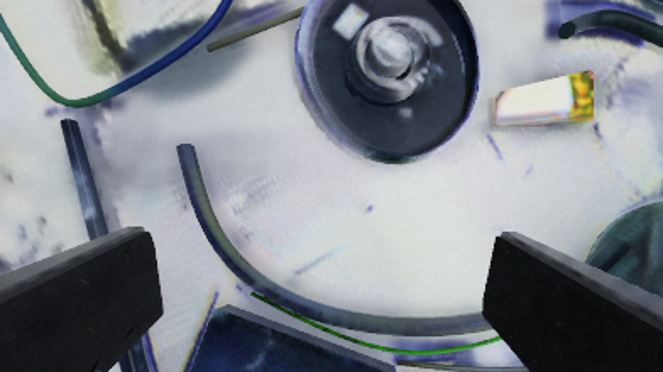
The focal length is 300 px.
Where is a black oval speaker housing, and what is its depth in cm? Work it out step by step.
Location: (364, 73)
Endpoints: (314, 111), (464, 11)
Span in the image = √((464 − 314)² + (111 − 11)²) = 180 px
Real span ≈ 8.1 cm
Depth = focal length × real span ÷ span in the image = 300 × 8.1 ÷ 180 = 13.5 cm
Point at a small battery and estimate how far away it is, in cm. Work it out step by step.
Location: (564, 98)
Endpoints: (542, 81), (544, 126)
Span in the image = √((544 − 542)² + (126 − 81)²) = 45 px
Real span ≈ 2.0 cm
Depth = focal length × real span ÷ span in the image = 300 × 2.0 ÷ 45 = 13.3 cm
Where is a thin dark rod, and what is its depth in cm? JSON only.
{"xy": [90, 196], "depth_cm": 14.7}
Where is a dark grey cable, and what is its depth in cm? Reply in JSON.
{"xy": [234, 256], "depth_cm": 13.9}
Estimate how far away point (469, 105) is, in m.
0.139
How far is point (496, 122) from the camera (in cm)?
13.6
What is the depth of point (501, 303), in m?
0.076
